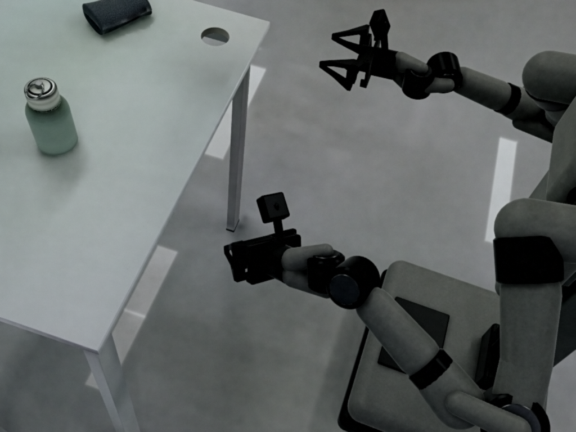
Question: depth from camera for the green metal bottle at [50, 129]
(A) 669 mm
(B) 1014 mm
(C) 441 mm
Answer: (B) 1014 mm

Question: Less than 3000 mm between the lens and point [93, 8]?
(A) No
(B) Yes
Answer: (B) Yes

Question: Which one is closer to the lens, point [558, 334] or point [408, 282], in this image?
(A) point [558, 334]
(B) point [408, 282]
Answer: (A) point [558, 334]

Question: Compared with point [550, 107], is point [407, 270] farther from the camera?
(A) No
(B) Yes
Answer: (B) Yes

Question: how far away is point [382, 292] from the camera in this shot
(A) 1674 mm
(B) 855 mm
Answer: (B) 855 mm

Question: Find the distance between point [503, 371] and the camera.
(A) 1325 mm
(B) 813 mm
Answer: (B) 813 mm

